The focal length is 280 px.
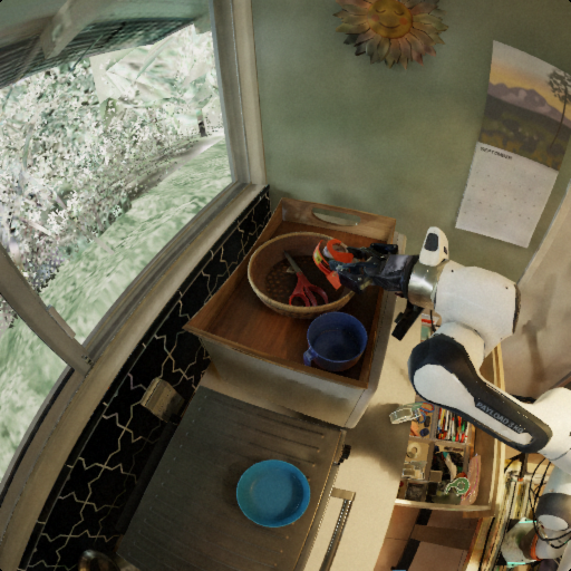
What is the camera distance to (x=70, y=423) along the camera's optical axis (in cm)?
37.8

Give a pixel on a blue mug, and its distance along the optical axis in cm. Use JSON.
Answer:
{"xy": [347, 344], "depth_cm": 51.6}

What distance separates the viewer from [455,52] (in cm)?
43.9

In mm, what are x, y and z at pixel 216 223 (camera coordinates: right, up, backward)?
(-206, 186, -799)

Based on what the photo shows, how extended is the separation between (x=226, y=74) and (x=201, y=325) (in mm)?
773

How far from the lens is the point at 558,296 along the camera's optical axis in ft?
2.552

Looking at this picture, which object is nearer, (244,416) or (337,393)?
(244,416)

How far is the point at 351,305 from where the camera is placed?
23.20 inches

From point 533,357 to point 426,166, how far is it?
1.255 m

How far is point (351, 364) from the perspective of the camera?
1.507 feet

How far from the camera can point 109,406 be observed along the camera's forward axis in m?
0.441

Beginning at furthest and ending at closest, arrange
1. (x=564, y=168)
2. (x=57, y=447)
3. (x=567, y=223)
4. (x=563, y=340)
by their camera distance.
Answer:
(x=563, y=340), (x=567, y=223), (x=564, y=168), (x=57, y=447)

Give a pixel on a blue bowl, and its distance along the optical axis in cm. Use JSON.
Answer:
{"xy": [260, 494], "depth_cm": 37.5}

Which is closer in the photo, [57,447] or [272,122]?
[57,447]

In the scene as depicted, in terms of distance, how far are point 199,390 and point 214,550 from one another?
0.322 metres

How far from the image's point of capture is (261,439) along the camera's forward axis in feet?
1.476

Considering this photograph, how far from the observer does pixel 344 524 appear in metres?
0.337

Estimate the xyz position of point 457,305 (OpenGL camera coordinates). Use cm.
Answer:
(24.5, -2.8, -34.1)

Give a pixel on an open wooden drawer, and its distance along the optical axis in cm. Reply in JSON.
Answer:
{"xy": [491, 507], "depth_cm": 47.6}

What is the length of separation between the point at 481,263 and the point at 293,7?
105.4 centimetres
